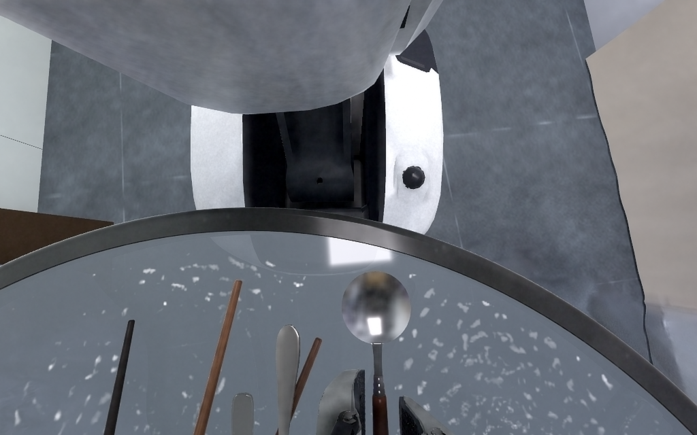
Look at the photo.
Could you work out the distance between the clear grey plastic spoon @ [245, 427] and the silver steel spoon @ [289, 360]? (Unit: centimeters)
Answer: Somewhere around 4.3 centimetres.
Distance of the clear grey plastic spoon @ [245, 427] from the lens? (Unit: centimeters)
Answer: Its depth is about 15.0 centimetres.
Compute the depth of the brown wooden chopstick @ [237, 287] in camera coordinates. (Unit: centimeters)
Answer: Close to 16.7 centimetres.
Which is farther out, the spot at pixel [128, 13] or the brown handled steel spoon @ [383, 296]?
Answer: The brown handled steel spoon @ [383, 296] is the farther one.
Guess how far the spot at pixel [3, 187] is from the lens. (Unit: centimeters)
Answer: It's about 84.7 centimetres away.
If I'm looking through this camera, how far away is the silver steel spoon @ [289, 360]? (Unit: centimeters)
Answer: Depth: 16.1 centimetres.
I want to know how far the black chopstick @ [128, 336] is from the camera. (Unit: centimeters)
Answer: Around 16.4 centimetres.
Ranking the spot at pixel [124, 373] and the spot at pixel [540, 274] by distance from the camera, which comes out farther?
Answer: The spot at pixel [540, 274].
